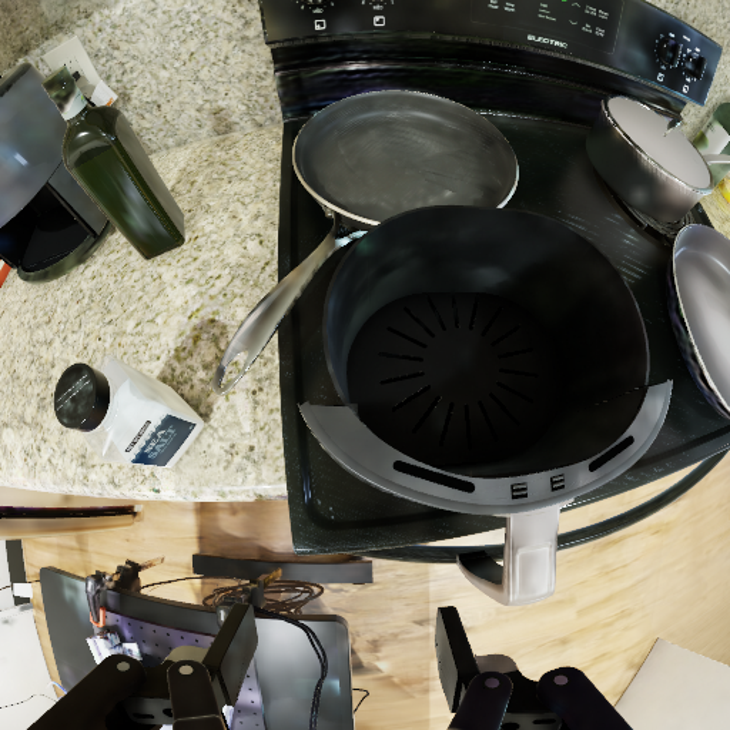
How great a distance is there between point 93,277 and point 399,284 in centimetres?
48.9

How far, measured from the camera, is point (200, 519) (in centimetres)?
119.1

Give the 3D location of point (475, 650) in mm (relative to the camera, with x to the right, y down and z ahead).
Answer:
(417, 1079, 1023)

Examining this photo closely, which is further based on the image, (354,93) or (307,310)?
(354,93)

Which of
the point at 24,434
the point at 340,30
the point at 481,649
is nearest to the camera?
the point at 340,30

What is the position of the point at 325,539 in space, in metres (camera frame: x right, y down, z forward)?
(-0.035, 0.155, 0.294)

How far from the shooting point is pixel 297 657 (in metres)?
0.39

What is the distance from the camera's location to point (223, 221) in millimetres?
470

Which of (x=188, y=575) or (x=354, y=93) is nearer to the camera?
(x=354, y=93)

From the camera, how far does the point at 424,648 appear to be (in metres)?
1.04

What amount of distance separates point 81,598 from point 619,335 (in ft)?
2.70

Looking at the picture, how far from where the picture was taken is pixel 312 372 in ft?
1.14

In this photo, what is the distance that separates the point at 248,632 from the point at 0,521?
3.250 ft

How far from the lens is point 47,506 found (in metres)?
0.67

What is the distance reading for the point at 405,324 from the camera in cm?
32.5

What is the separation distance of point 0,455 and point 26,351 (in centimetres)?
18.1

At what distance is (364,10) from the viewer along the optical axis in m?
0.29
